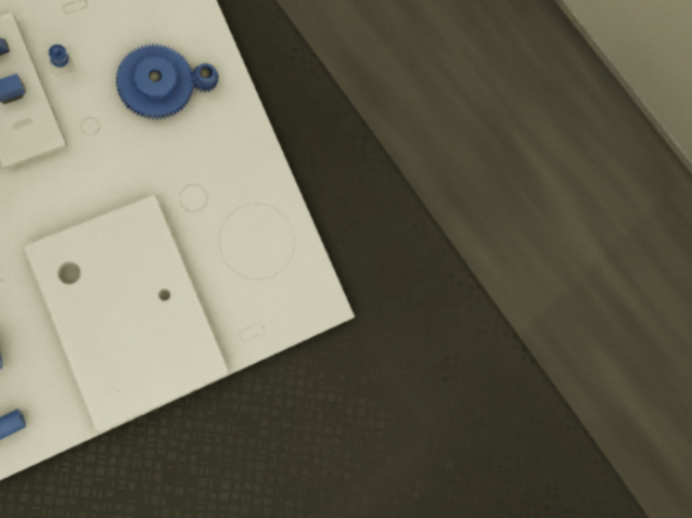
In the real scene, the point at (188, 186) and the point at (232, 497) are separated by 24 cm, point to point.
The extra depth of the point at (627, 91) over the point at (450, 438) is 90 cm.
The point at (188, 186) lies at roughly 62 cm from the camera.
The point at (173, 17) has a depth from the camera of 62 cm.
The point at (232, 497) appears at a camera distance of 61 cm.
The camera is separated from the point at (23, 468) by 57 cm.
